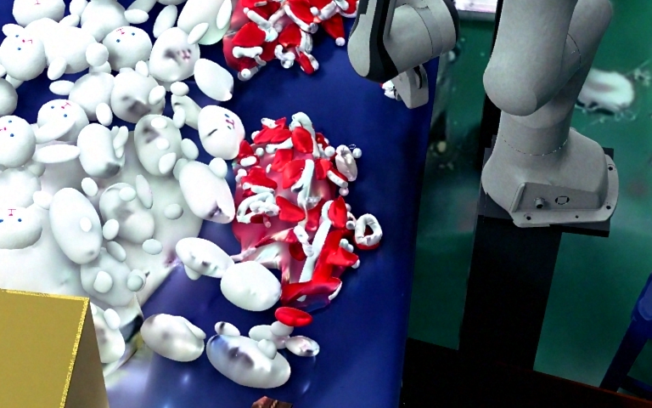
What depth would a depth sensor at the camera report for the white plush toy seen at column 262, row 367? In feet, please.
Answer: Roughly 8.4 feet from the viewpoint.
What's the range from the camera to the plush rabbit seen at column 74, row 239? In feet, please.
Answer: Around 8.7 feet.
What is the depth value of the point at column 223, row 187? In feet, please.
Answer: Around 9.1 feet.
Give me the range from the camera to the point at column 75, row 246. In feet, please.
Answer: Around 8.7 feet.
What's the z-distance of the point at column 48, row 122 from the camera? In feet, please.
Answer: 9.2 feet from the camera.
Quick one: depth of the point at column 42, row 42? In feet, please.
Answer: I'd say 9.4 feet.
Distance of the white plush toy seen at column 262, row 367 relative to the plush rabbit seen at column 74, row 239? In feet, please.
Answer: Around 1.2 feet, point to point.
